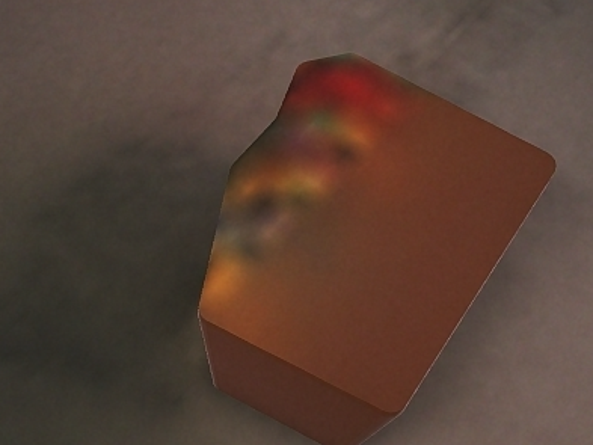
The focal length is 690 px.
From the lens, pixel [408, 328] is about 319 millimetres away.
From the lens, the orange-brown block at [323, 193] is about 350 millimetres away.
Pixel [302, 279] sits 332 millimetres from the camera.
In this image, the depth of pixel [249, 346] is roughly 325 millimetres.
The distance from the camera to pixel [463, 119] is 362 millimetres.
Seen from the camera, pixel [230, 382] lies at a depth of 369 millimetres.
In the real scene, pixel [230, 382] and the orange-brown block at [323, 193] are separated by 112 millimetres, point to point.
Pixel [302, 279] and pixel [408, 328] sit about 55 millimetres from each other.
